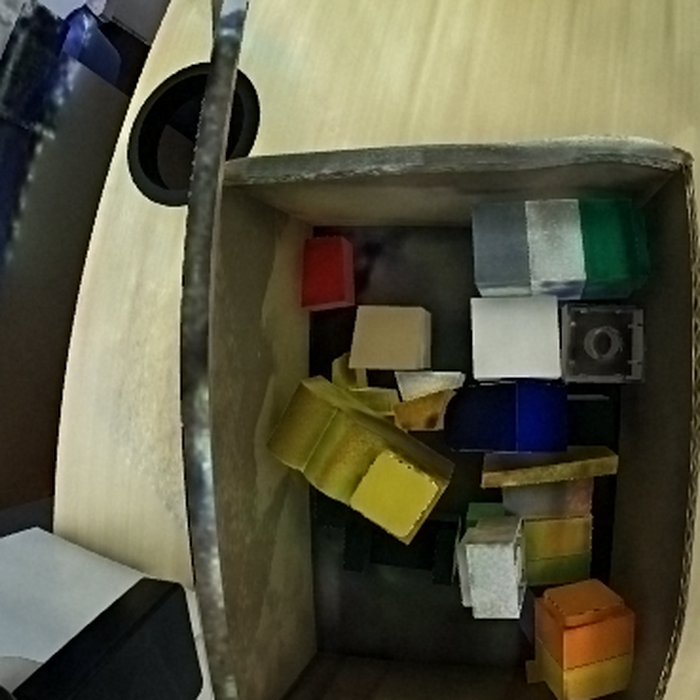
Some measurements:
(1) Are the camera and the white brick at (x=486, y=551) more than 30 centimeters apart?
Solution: no
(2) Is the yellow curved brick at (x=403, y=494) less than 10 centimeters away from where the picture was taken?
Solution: no
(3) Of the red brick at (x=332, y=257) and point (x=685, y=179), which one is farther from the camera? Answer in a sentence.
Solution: It's the red brick at (x=332, y=257).
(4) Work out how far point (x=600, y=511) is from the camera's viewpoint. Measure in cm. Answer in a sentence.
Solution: It's about 24.3 centimeters away.
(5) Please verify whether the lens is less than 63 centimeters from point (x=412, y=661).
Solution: yes
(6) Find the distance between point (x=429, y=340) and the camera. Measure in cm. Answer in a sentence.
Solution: Its depth is about 26.0 centimeters.
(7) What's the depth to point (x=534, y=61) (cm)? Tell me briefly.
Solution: 25.6 centimeters or so.
